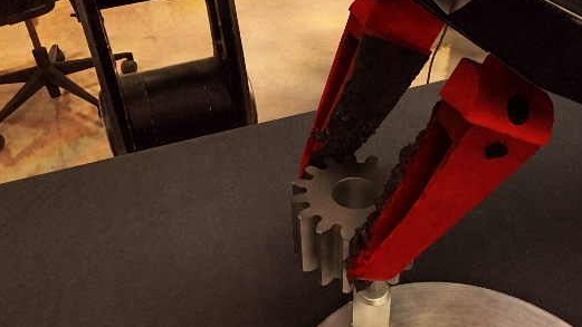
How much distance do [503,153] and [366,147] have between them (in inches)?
8.19

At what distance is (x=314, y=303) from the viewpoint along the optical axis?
25.2 centimetres

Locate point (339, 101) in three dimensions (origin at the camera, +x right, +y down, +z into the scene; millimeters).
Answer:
(16, -21, 181)

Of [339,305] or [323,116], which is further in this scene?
[339,305]

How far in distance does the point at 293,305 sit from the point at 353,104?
0.362 feet

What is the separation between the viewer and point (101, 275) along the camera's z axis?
0.270 m

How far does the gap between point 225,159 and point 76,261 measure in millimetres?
108

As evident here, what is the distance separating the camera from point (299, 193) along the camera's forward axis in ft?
0.602

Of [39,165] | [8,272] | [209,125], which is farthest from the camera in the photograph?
[39,165]

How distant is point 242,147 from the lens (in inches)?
13.71

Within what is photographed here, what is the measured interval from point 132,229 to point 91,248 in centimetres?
2.4

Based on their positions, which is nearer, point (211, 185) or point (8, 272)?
point (8, 272)

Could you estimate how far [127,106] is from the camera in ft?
2.061

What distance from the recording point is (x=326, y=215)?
0.170m

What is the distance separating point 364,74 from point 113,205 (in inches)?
7.56

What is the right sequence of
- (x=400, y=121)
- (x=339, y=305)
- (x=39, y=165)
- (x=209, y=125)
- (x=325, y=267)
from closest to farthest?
(x=325, y=267)
(x=339, y=305)
(x=400, y=121)
(x=209, y=125)
(x=39, y=165)

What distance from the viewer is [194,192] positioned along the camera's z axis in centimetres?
31.6

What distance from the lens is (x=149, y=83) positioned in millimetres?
647

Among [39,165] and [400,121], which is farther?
[39,165]

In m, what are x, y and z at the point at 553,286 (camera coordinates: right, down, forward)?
(0.118, 0.055, 0.253)

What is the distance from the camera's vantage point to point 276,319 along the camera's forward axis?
9.66 inches

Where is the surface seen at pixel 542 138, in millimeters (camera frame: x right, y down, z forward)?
(60, -6, 135)

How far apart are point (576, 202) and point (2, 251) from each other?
1.010 ft
